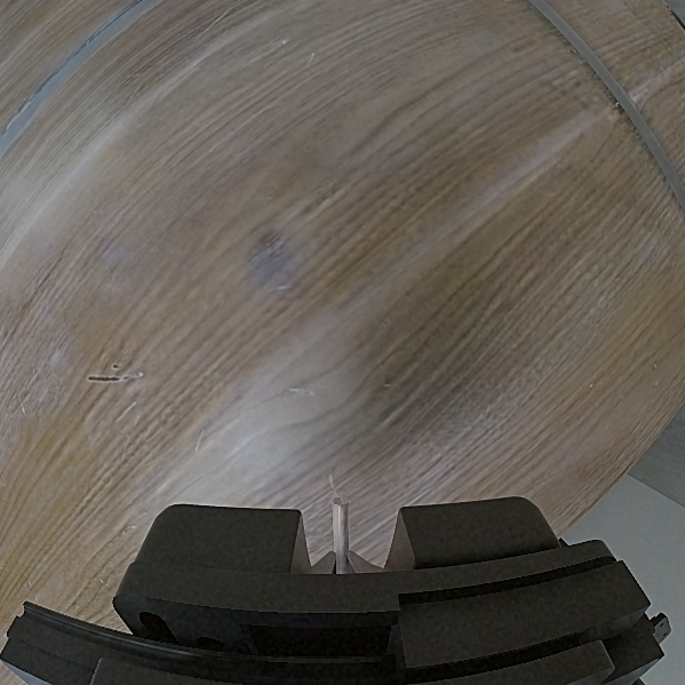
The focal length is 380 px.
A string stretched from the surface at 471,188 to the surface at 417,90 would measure 6.4 cm.
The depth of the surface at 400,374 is 19.2 cm.
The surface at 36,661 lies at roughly 2.1 cm from the camera.
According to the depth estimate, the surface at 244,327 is 18.6 cm from the camera.
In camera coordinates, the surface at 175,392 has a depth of 18.7 cm.
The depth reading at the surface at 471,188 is 18.5 cm.
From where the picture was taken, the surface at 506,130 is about 18.3 cm away.
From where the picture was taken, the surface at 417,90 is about 17.8 cm away.
